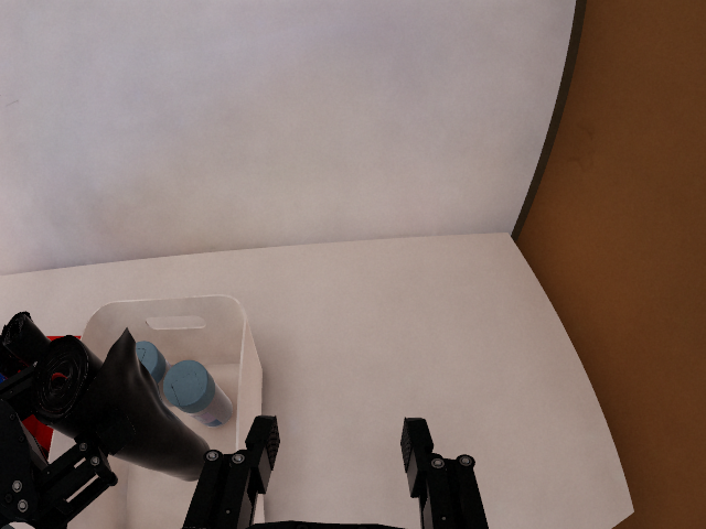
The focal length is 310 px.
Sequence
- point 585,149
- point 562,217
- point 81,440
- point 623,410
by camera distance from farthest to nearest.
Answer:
point 562,217, point 585,149, point 623,410, point 81,440

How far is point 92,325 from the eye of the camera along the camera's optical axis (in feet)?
0.828

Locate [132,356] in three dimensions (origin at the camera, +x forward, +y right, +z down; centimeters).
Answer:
(13.0, -11.5, 4.8)

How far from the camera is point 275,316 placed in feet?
1.312

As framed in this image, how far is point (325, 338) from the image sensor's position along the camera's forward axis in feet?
1.239

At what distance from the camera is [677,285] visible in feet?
0.662

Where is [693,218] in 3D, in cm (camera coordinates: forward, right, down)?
(17.6, 34.4, -4.6)

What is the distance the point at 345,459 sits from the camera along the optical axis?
274 millimetres

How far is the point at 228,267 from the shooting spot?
46.3 centimetres

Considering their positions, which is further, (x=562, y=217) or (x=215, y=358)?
(x=562, y=217)

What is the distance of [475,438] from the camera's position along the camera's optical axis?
284 millimetres

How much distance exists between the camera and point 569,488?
0.223 metres

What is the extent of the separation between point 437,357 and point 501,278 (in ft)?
0.597

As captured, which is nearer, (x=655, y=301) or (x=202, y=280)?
(x=655, y=301)

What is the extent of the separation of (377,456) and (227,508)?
0.813 feet

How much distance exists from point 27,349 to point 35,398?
0.656ft

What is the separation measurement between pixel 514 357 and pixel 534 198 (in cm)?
28.5
